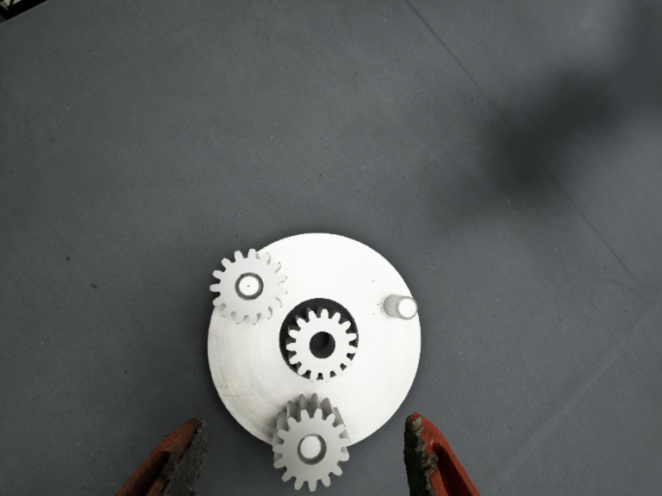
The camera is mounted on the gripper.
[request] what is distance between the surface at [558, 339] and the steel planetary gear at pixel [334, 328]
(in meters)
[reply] Close to 0.175 meters.
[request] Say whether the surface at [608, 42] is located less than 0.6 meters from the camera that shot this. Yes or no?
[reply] yes
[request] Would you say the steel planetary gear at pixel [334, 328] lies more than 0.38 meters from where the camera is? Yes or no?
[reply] no
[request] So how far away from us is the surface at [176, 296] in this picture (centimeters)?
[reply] It's 20.2 centimeters away.
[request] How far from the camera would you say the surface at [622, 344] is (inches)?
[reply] Approximately 9.6 inches.
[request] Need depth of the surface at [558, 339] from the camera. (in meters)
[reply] I'd estimate 0.235 meters.
